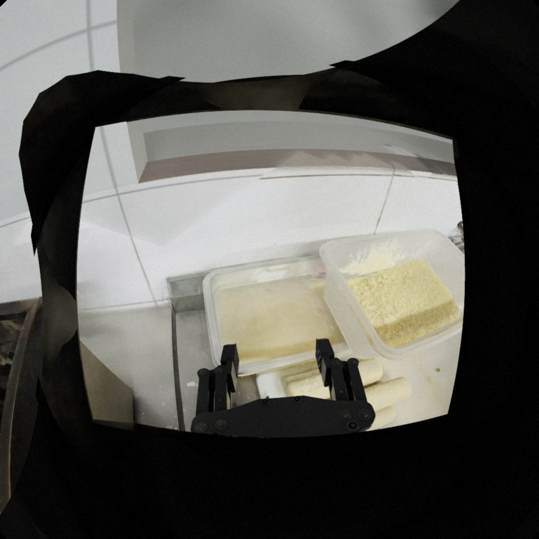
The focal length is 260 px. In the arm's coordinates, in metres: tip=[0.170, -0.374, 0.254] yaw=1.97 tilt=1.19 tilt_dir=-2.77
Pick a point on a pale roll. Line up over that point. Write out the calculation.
Pale roll: pixel (400, 390)
Where the gripper would land: (263, 430)
Offset right in the image ≈ 0.246 m
Offset up in the image ≈ 0.028 m
Image right, in the arm's axes = (cos(yaw), sin(yaw)) = (cos(1.97), sin(1.97)) = (-0.389, 0.921)
Image up, in the arm's axes = (-sin(yaw), cos(yaw)) = (-0.921, -0.389)
Move = offset right × image right + offset up × image up = 0.246 × (-0.389, 0.921) + 0.028 × (-0.921, -0.389) = (-0.121, 0.216) m
Target = tip + move = (0.170, -0.374) + (-0.121, 0.216) = (0.049, -0.158) m
Length of the move = √((-0.121)² + 0.216²) = 0.248 m
Lined up before moving (within 0.02 m)? 0.248 ≥ 0.02, so no
